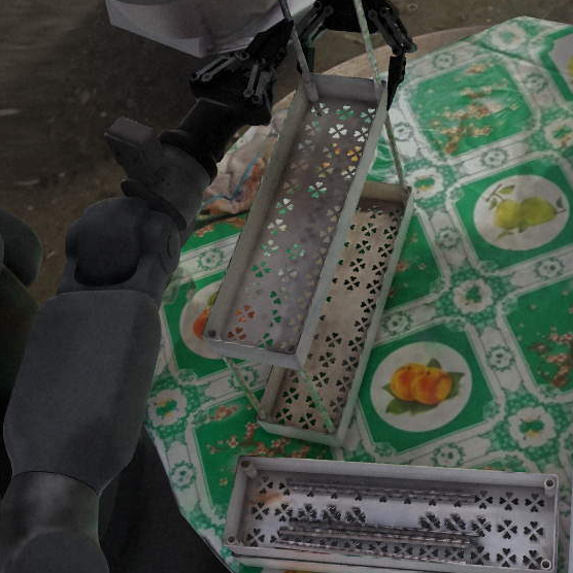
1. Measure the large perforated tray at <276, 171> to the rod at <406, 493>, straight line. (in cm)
36.8cm.
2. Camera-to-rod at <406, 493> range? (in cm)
115.5cm.
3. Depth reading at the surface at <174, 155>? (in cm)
104.6cm.
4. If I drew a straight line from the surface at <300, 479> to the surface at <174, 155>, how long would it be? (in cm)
38.5cm.
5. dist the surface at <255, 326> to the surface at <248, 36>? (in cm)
124.0cm.
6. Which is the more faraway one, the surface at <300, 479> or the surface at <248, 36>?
The surface at <248, 36>.
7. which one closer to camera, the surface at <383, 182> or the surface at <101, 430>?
The surface at <101, 430>.
